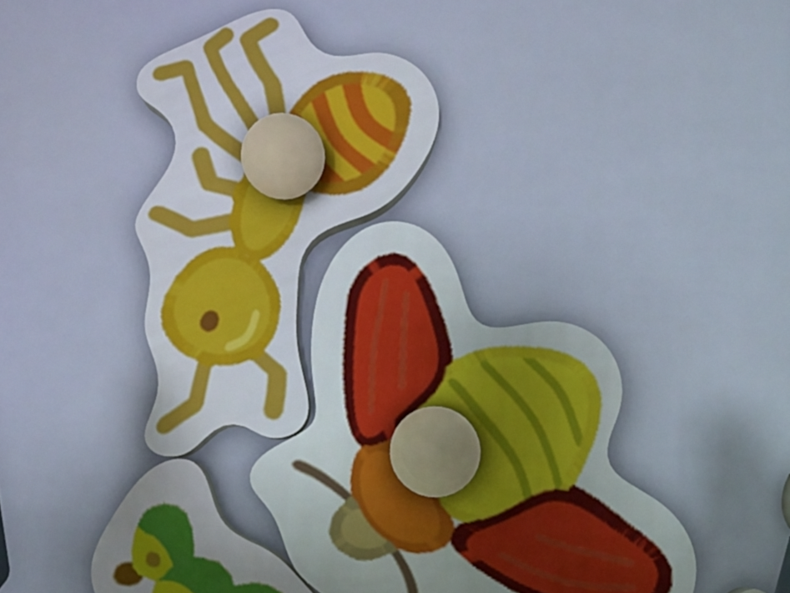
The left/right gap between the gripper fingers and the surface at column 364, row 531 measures 0.4 cm left.
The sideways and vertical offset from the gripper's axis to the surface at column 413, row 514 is 0.3 cm right and 2.0 cm down.
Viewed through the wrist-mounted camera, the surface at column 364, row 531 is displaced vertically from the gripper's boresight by 2.2 cm down.
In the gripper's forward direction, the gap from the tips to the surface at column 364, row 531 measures 3.0 cm.
